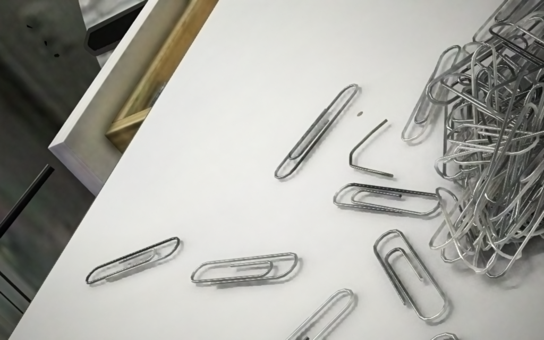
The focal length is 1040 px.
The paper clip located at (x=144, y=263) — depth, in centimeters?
Approx. 37.5 cm.
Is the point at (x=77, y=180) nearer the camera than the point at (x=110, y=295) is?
No.
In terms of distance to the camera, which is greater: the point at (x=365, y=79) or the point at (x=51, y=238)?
The point at (x=51, y=238).
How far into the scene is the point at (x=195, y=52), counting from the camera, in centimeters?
Approx. 51.8 cm.
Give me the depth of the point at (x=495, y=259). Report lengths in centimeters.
Approx. 25.3 cm.
